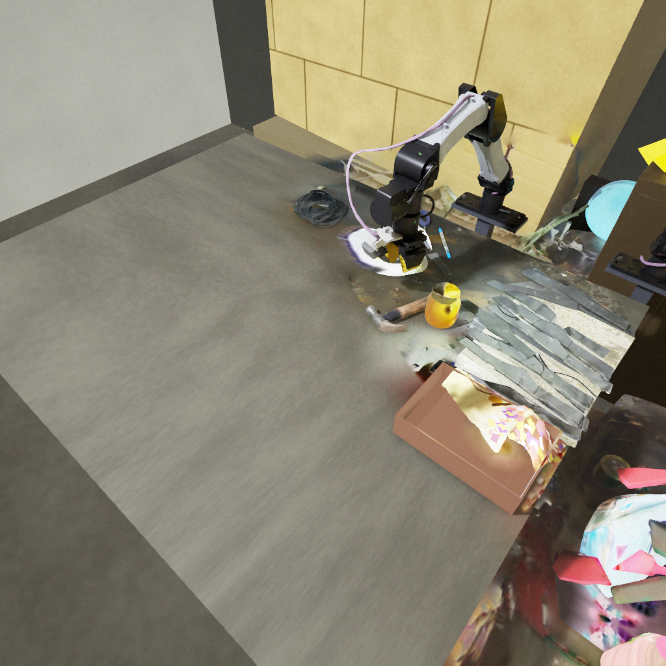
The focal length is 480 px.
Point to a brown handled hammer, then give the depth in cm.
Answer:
[419, 306], 113.6 cm

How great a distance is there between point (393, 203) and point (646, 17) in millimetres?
996

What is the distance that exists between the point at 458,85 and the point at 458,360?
1.08 metres

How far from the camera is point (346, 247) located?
132.2cm

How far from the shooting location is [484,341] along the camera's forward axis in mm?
1064

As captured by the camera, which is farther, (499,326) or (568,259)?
(568,259)

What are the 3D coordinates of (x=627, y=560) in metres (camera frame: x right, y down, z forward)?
(0.548, 0.423, 0.887)

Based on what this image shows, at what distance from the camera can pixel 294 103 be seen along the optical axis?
2.16 metres

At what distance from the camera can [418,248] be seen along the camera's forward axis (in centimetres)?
106.5

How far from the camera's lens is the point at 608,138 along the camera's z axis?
176.4 centimetres

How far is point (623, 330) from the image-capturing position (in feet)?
3.62

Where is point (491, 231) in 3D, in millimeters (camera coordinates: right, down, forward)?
(486, -310, 1466)

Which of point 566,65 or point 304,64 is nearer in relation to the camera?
point 566,65

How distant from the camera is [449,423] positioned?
3.067ft

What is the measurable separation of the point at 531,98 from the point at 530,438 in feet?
3.80

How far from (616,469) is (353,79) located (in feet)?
5.35

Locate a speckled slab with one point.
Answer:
(598, 328)

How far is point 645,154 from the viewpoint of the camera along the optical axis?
1436mm

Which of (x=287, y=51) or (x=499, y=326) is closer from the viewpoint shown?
(x=499, y=326)
